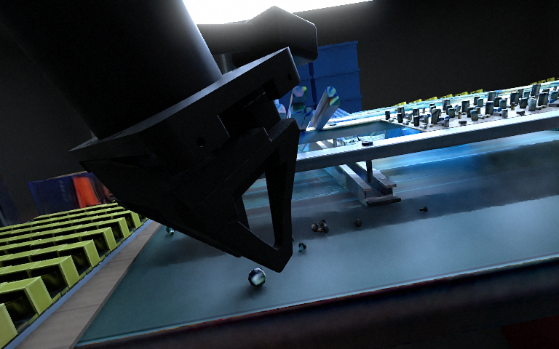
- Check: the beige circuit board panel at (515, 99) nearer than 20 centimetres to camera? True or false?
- False
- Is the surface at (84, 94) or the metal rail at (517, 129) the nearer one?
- The surface at (84, 94)
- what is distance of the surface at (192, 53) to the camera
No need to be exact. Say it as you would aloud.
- Nine centimetres
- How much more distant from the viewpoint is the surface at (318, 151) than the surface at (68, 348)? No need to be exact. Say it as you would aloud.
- Fourteen centimetres
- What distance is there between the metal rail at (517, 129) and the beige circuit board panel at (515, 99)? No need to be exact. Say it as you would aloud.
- Eleven centimetres
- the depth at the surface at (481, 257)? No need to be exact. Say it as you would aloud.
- Fourteen centimetres
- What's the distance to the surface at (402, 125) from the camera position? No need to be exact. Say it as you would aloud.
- Thirty-one centimetres
